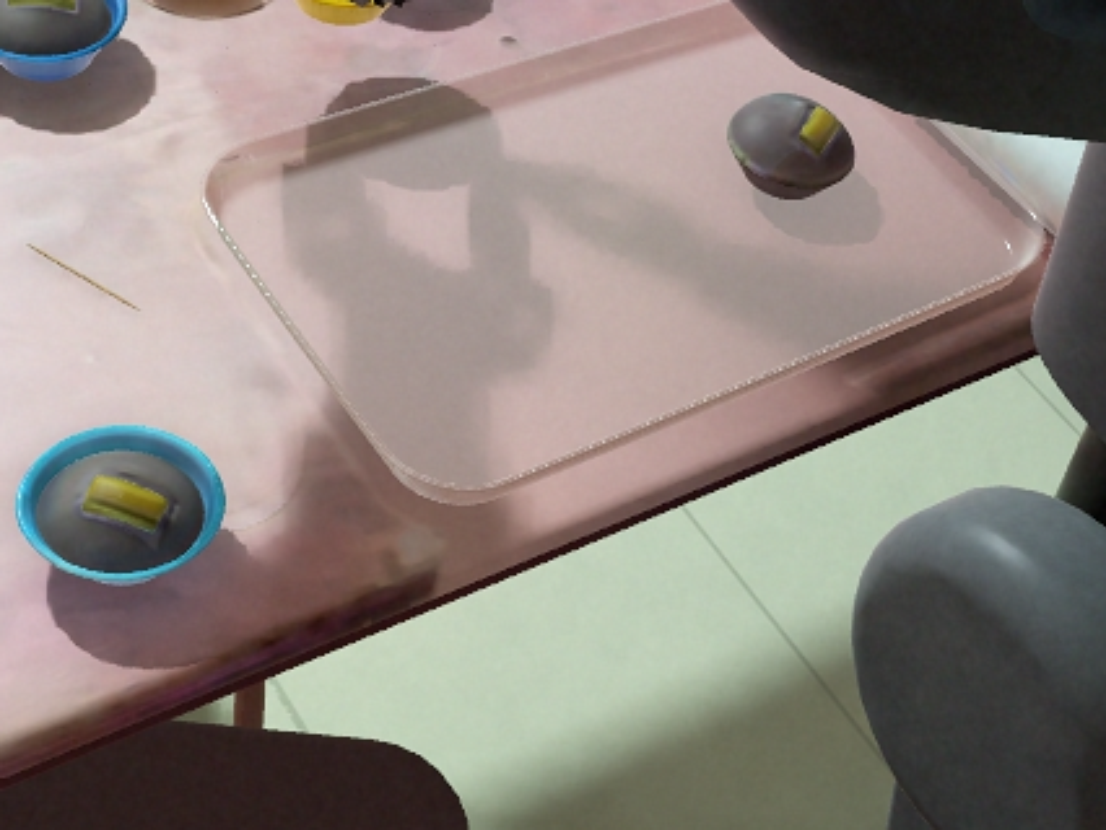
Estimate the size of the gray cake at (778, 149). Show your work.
Real size ≈ 5.3 cm
Edge pixels: (741, 168), (838, 120)
Size in the image = √((838 − 741)² + (168 − 120)²) = 108 px
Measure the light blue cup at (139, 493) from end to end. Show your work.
Real size ≈ 7.5 cm
Edge pixels: (34, 547), (209, 459)
Size in the image = √((209 − 34)² + (547 − 459)²) = 196 px
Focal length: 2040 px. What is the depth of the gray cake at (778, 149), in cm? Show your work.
Depth = focal length × real size ÷ size in the image = 2040 × 5.3 ÷ 108 = 100.1 cm
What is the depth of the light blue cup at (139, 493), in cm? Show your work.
Depth = focal length × real size ÷ size in the image = 2040 × 7.5 ÷ 196 = 78.1 cm
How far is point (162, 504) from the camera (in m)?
0.764
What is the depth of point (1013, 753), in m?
0.670
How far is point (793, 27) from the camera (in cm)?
36.9
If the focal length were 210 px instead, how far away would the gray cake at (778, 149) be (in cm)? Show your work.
Depth = focal length × real size ÷ size in the image = 210 × 5.3 ÷ 108 = 10.3 cm
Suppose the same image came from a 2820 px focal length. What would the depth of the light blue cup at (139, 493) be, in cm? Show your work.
Depth = focal length × real size ÷ size in the image = 2820 × 7.5 ÷ 196 = 107.9 cm
